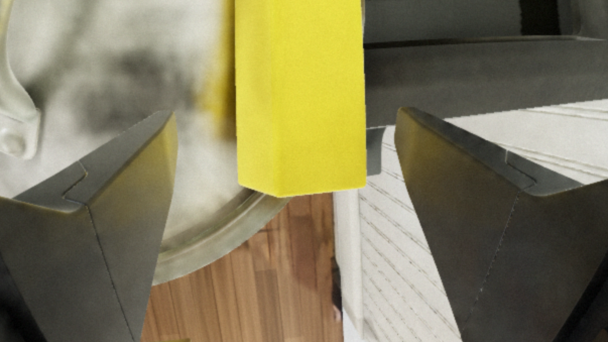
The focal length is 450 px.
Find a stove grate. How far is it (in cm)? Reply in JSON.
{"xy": [405, 82], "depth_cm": 15.3}
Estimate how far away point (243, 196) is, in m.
0.149
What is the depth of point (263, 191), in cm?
11.3
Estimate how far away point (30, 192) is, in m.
0.064
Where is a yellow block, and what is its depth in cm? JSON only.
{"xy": [281, 112], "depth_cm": 10.6}
